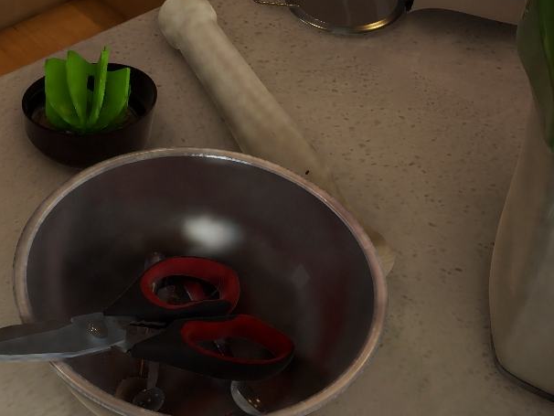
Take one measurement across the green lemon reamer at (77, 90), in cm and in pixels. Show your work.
Real size ≈ 5.6 cm
Edges: (44, 92), (130, 88)
Size in the image = √((130 - 44)² + (92 - 88)²) = 86 px
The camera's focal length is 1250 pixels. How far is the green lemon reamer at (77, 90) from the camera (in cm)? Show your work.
Depth = focal length × real size / size in the image = 1250 × 5.6 / 86 = 81.4 cm
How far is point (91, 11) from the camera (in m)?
1.472
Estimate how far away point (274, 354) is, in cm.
70.8
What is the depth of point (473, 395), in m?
0.716
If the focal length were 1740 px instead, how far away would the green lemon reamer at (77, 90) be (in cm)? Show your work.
Depth = focal length × real size / size in the image = 1740 × 5.6 / 86 = 113.3 cm
